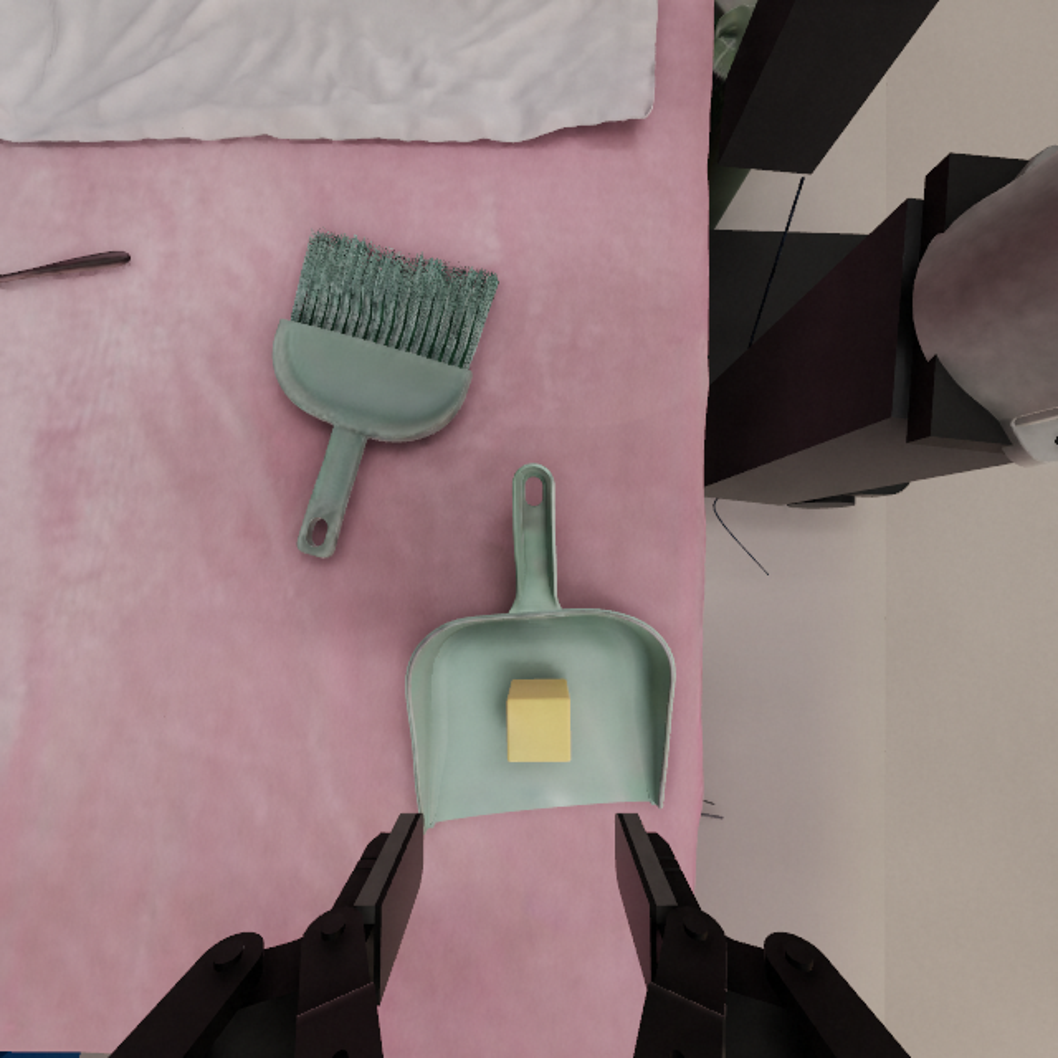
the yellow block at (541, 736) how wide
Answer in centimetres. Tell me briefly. For the yellow block at (541, 736), the width is 3.1 cm.
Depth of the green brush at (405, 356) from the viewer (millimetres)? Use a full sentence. The green brush at (405, 356) lies at roughly 240 mm from the camera.
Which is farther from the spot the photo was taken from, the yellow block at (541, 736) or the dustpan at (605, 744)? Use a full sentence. Seen from the camera, of the yellow block at (541, 736) and the dustpan at (605, 744) the further one is the dustpan.
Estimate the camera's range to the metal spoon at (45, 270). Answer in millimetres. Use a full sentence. The metal spoon at (45, 270) has a depth from the camera of 255 mm.
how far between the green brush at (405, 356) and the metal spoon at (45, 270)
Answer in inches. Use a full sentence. The vector from the green brush at (405, 356) to the metal spoon at (45, 270) has a length of 9.4 in.
